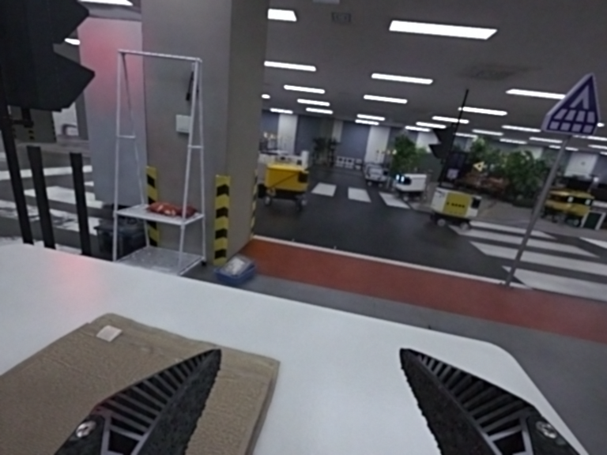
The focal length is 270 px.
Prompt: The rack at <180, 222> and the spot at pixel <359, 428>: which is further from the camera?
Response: the rack at <180, 222>

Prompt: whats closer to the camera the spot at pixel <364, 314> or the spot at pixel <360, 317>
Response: the spot at pixel <360, 317>

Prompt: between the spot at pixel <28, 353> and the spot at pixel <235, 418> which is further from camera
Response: the spot at pixel <28, 353>

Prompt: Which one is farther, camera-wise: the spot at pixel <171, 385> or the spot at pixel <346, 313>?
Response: the spot at pixel <346, 313>

